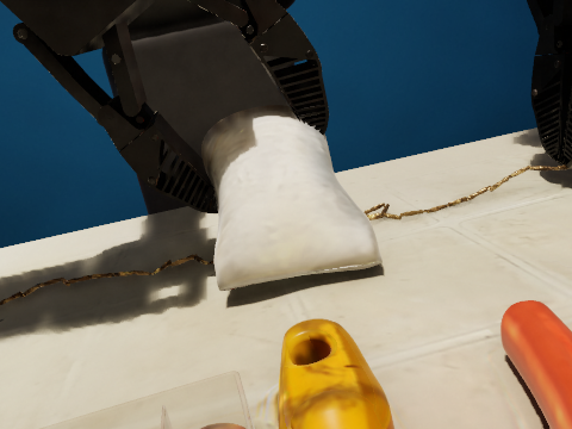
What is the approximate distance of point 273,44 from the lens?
0.21m

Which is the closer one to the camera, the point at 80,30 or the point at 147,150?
the point at 80,30

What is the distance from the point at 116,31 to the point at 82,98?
0.113ft

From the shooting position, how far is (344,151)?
2092mm

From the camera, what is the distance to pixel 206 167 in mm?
232

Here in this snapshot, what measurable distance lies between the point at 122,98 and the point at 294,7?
1.86m

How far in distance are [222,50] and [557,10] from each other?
0.26m

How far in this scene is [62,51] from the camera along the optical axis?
7.22 inches

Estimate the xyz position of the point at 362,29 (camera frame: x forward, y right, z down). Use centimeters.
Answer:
(195.1, 32.5, -78.7)

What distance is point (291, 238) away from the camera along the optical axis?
0.646 feet

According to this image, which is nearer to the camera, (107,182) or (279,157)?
(279,157)

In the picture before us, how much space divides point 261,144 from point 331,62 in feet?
6.15

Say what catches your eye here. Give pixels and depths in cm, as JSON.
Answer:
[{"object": "gold link chain", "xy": [378, 215], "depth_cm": 26.6}, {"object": "white cushion", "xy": [316, 225], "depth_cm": 19.9}, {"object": "orange pliers", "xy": [534, 348], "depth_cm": 11.9}]

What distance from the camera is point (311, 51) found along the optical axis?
21.1cm

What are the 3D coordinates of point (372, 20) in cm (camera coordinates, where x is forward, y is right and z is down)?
(194.8, 36.5, -82.0)

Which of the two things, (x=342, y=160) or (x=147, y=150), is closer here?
(x=147, y=150)

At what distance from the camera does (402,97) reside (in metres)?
2.06

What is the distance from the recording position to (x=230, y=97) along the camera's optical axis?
42.5 centimetres
